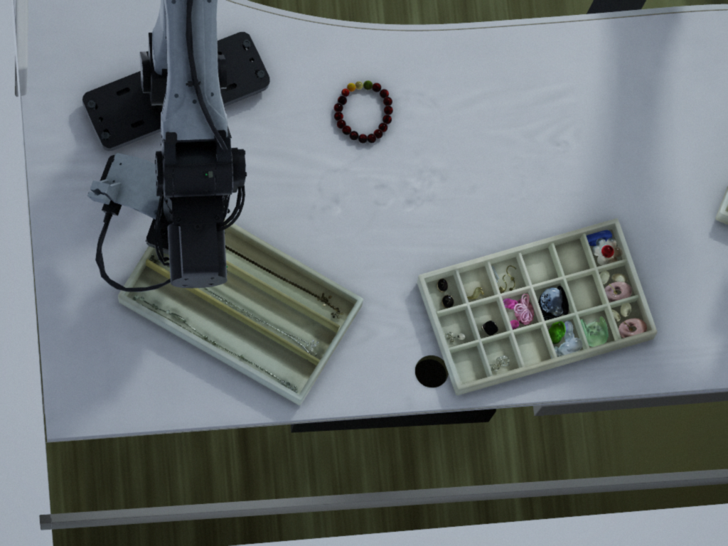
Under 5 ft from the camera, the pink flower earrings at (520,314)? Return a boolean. False
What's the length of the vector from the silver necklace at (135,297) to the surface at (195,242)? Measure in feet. Around 0.8 ft.
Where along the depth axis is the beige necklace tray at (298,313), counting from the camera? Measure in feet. Around 9.3 ft.
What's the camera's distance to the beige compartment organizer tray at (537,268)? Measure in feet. Around 9.4 ft.
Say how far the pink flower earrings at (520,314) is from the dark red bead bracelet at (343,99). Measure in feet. Around 1.0 ft.
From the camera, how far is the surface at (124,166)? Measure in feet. Around 8.9 ft.
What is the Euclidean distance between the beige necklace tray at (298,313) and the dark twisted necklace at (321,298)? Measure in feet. Around 0.1 ft.
